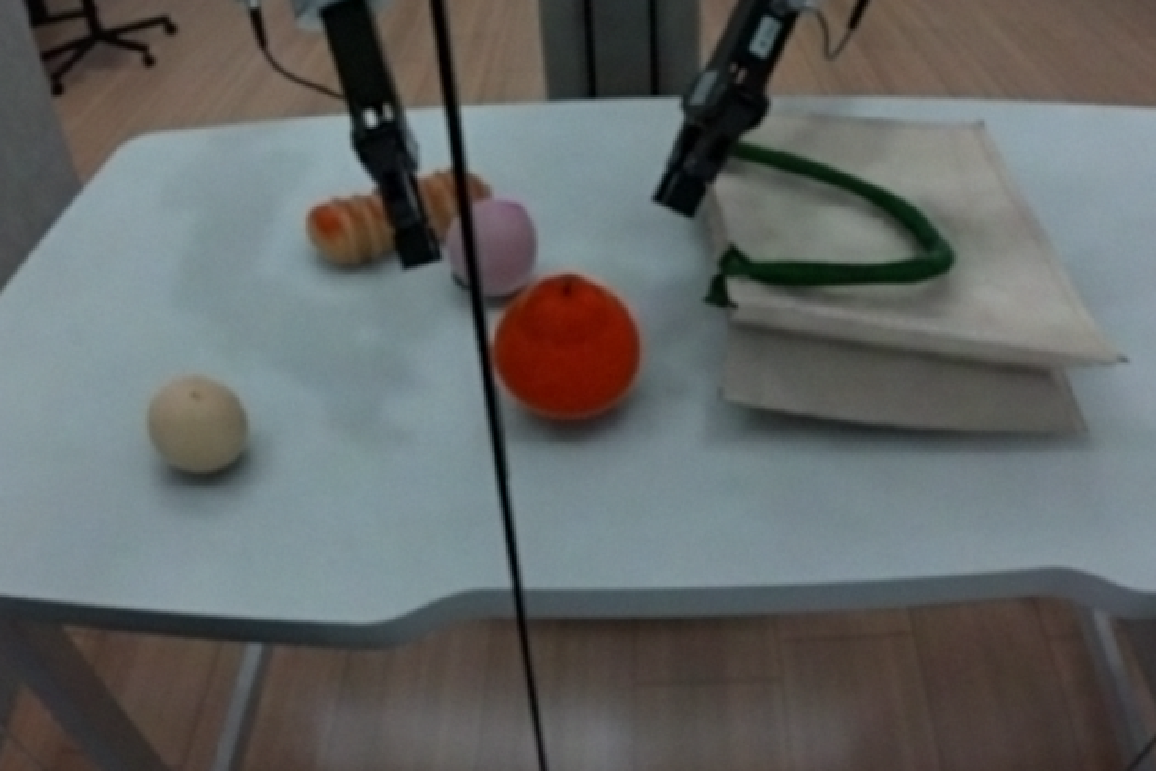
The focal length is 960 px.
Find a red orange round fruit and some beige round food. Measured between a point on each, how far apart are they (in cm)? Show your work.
Red orange round fruit: pixel (577, 336), depth: about 51.3 cm
Beige round food: pixel (217, 417), depth: about 52.3 cm
Difference in the image plane: about 20.7 cm
Depth difference = 52.3 - 51.3 = 1.0 cm
Straight-line distance = sqrt(difference in the image plane^2 + depth difference^2) = sqrt(20.7^2 + 1.0^2) = 20.7 cm
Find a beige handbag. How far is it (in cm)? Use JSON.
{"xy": [885, 219], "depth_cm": 60.7}
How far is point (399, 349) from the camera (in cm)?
62.4
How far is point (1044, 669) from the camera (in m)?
1.137
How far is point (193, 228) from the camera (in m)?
0.781
